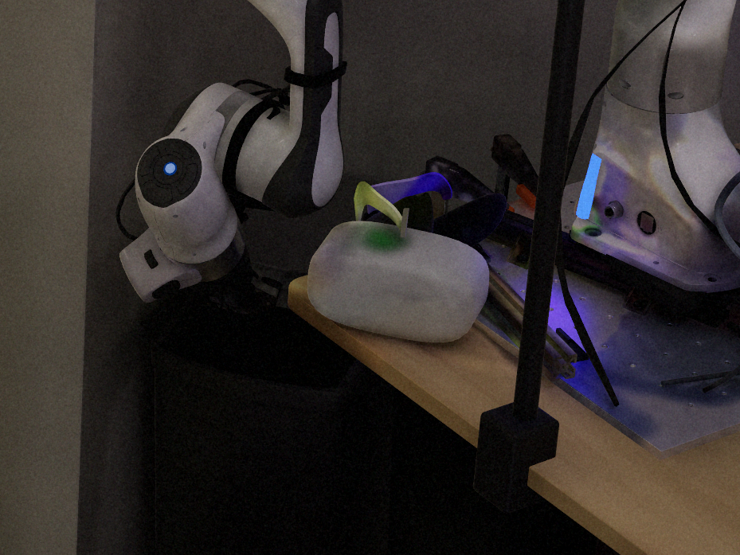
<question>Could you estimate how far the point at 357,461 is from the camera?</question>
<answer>3.56 meters</answer>
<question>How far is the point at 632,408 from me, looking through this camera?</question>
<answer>2.73 meters</answer>
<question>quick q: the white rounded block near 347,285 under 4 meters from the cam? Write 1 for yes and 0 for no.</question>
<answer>1</answer>
